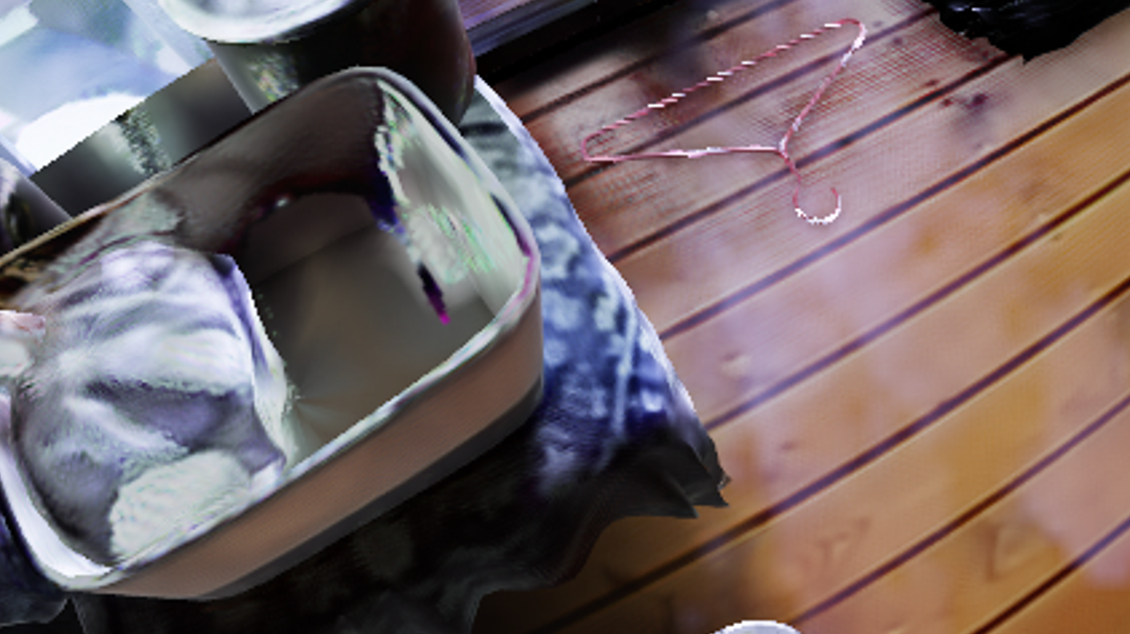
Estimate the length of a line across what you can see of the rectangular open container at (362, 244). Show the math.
True span: about 23.7 cm
Edges: (153, 177), (355, 529)
Apparent span = sqrt((355 - 153)^2 + (529 - 177)^2) = 406 px
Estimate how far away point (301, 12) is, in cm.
49.0
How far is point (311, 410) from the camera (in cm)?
58.3
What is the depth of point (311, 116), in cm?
52.0
